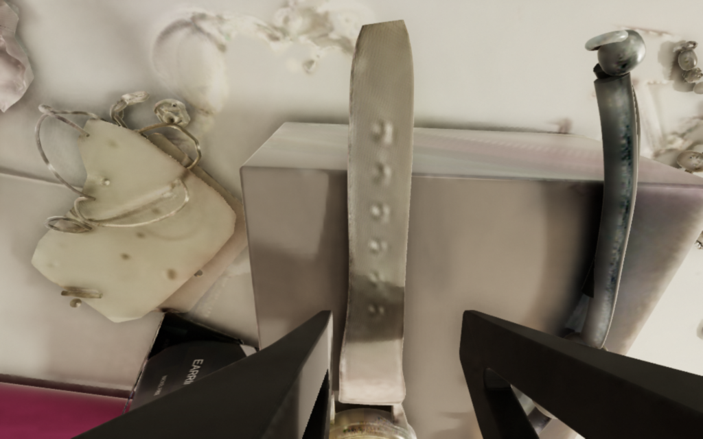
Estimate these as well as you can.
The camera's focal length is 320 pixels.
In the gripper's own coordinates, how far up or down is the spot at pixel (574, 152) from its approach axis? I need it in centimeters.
4.4 up
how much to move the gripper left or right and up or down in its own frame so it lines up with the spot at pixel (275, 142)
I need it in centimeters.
3.4 left, 4.8 up
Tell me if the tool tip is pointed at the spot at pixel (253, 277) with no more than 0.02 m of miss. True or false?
false
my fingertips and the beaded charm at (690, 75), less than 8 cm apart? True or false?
false
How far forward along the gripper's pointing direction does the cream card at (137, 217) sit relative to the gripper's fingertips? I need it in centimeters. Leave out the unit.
5.1
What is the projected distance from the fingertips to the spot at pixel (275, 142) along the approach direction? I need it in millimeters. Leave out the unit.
25
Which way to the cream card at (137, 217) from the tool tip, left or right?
left
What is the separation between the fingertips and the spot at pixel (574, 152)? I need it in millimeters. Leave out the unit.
79
